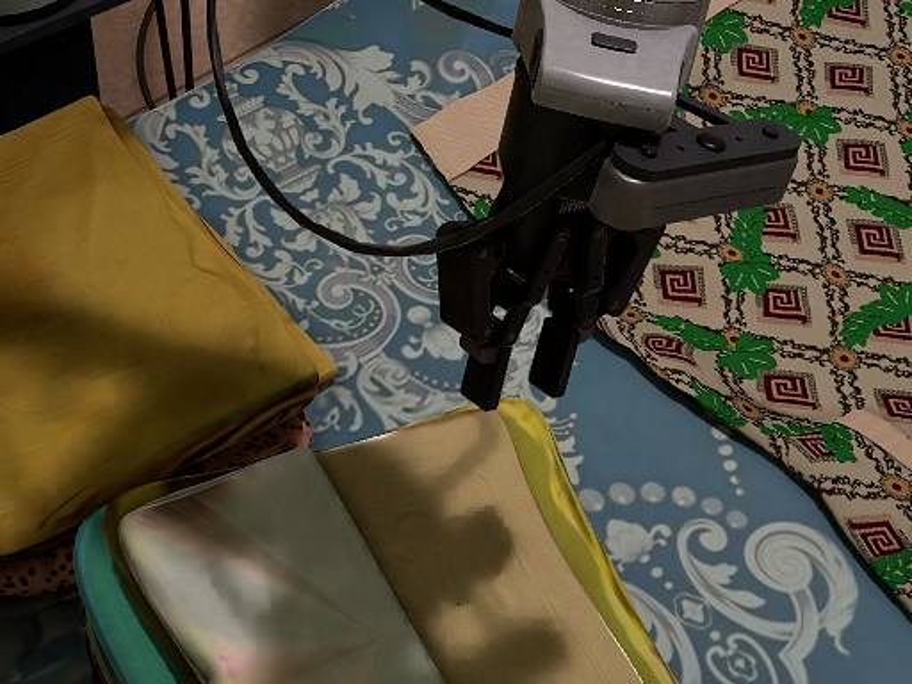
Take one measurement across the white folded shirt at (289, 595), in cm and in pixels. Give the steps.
True span ≈ 12.0 cm
Endpoints: (183, 657), (369, 550)
Apparent span = √((369 - 183)² + (657 - 550)²) = 215 px
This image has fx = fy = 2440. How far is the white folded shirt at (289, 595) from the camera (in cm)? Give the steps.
Distance from the camera = focal length × true span / apparent span = 2440 × 12.0 / 215 = 136.2 cm
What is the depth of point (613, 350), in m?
1.602
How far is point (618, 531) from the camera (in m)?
1.525
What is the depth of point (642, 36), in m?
1.117
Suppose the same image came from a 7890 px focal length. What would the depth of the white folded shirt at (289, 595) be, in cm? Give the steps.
Distance from the camera = focal length × true span / apparent span = 7890 × 12.0 / 215 = 440.4 cm
